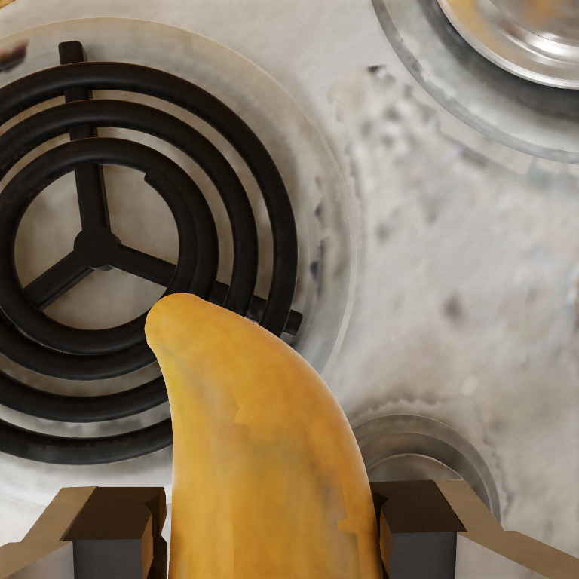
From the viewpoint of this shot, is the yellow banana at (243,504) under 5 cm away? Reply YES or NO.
NO

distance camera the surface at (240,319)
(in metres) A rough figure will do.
In this image, the depth of the surface at (240,319) is roughly 0.09 m.

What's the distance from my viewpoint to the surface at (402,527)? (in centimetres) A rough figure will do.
Relative to the camera, the surface at (402,527) sits at a depth of 7 cm.

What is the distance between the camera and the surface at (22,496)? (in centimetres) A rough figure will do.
Along the camera's viewing axis, the surface at (22,496) is 14 cm out.

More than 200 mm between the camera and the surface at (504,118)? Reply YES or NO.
NO

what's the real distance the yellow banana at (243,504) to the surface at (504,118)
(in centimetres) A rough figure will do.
From the yellow banana at (243,504) to the surface at (504,118) it is 13 cm.

